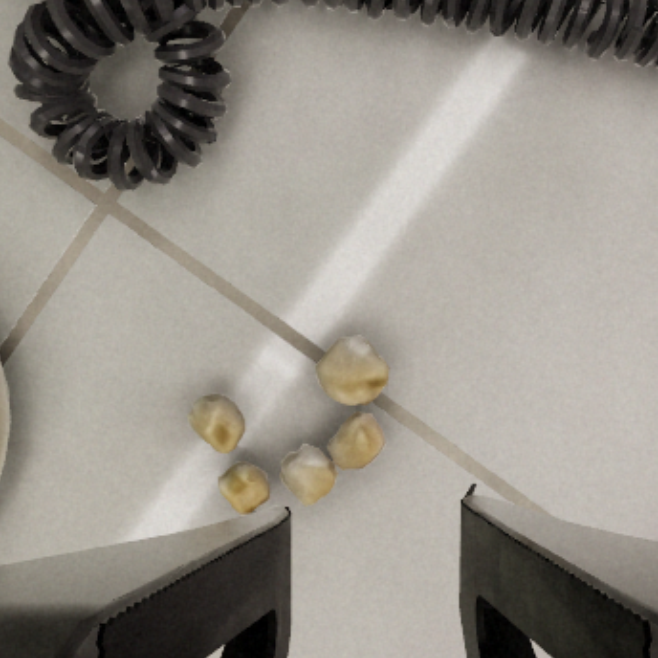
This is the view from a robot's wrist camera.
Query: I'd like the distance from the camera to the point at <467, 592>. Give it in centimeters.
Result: 9.5 centimeters
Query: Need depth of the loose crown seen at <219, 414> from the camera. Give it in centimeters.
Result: 16.6 centimeters
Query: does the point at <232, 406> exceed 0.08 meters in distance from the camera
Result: yes
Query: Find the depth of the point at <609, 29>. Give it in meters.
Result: 0.139 meters
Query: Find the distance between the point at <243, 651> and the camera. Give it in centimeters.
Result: 9.3 centimeters
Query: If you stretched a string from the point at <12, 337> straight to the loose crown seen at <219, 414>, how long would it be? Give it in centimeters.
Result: 5.6 centimeters
